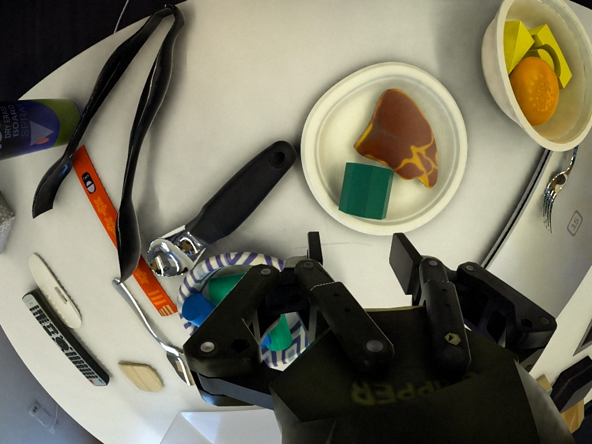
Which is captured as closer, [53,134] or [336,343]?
[336,343]

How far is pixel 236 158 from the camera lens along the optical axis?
24.3 centimetres

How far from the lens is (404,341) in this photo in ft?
0.27

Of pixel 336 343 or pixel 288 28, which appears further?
pixel 288 28

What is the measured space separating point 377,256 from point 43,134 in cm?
34.3

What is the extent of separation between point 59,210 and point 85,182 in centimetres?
7.0

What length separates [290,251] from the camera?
0.905ft

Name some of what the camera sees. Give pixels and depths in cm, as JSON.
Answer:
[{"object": "toy steak", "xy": [402, 148], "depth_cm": 22.3}, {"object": "small beige wooden block", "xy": [147, 380], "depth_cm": 35.6}, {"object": "black kitchen utensil", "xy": [129, 237], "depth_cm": 23.6}, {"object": "orange strip", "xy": [102, 202], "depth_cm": 25.4}, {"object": "black handled utensil", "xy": [213, 224], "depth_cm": 23.7}, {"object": "green block", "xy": [371, 192], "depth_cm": 20.7}]

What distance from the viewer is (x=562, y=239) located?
24.8 centimetres

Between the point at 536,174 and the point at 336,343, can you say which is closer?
the point at 336,343

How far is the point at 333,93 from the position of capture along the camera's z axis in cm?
20.9

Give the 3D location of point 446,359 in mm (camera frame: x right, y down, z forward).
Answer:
(42, 39, 66)

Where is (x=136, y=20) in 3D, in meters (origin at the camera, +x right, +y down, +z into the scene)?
(-0.610, -0.771, 0.778)

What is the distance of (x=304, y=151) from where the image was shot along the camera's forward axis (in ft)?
0.74

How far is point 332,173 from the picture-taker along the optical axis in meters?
0.24

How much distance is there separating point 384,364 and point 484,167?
0.26 m

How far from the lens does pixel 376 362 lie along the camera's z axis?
0.07 meters

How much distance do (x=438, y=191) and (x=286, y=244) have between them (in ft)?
0.50
